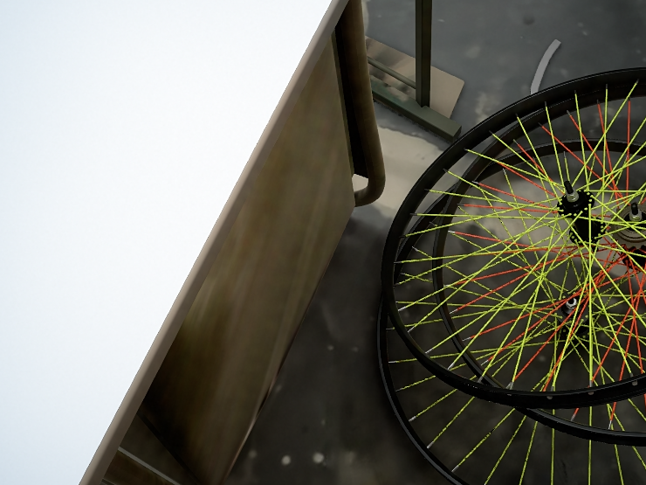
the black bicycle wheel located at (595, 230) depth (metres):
1.25
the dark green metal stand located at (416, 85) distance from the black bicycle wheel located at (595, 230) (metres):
0.40
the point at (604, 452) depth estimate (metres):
1.34
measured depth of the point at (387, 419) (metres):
1.38
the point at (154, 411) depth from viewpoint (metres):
0.87
